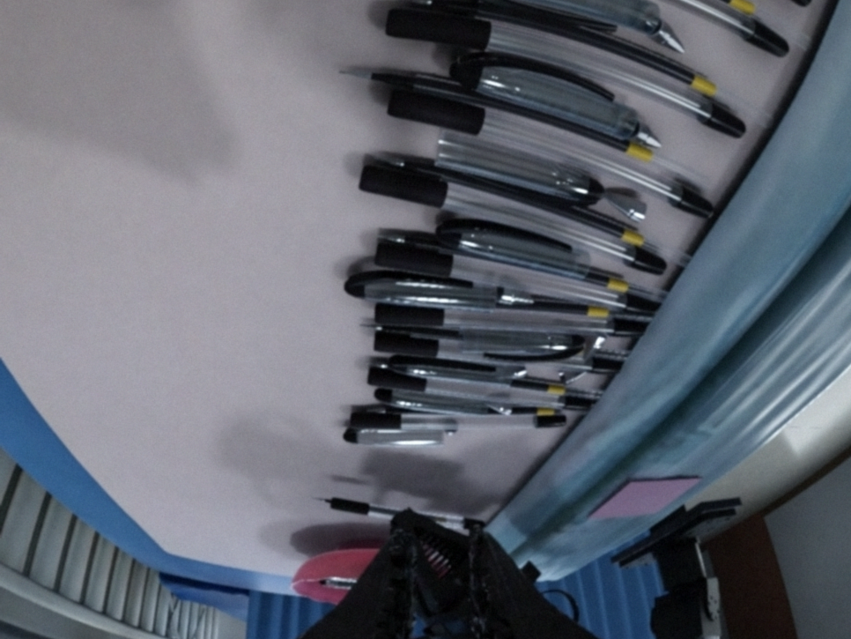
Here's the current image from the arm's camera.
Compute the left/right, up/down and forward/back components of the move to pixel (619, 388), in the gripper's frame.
0.097 meters to the right / 0.013 meters down / 0.119 meters forward.
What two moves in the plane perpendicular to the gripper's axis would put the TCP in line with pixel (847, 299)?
0.178 meters to the right / 0.057 meters up.
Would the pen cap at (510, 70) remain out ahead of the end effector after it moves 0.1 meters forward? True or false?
False.
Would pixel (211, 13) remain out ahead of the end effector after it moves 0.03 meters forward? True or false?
True.
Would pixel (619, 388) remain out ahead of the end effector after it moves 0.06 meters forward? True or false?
True.
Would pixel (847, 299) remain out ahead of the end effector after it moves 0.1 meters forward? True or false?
False.
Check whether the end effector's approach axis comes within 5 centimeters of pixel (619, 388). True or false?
False.
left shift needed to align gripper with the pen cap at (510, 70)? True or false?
False.
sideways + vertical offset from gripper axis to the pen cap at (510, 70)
0.021 meters to the right / 0.117 meters up.
